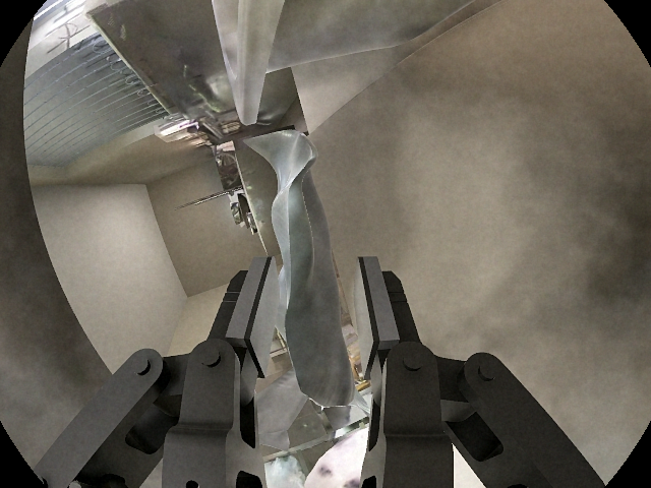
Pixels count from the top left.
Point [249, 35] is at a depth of 4.2 cm.
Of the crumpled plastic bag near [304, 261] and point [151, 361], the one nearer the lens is point [151, 361].
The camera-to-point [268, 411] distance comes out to 25.0 cm.
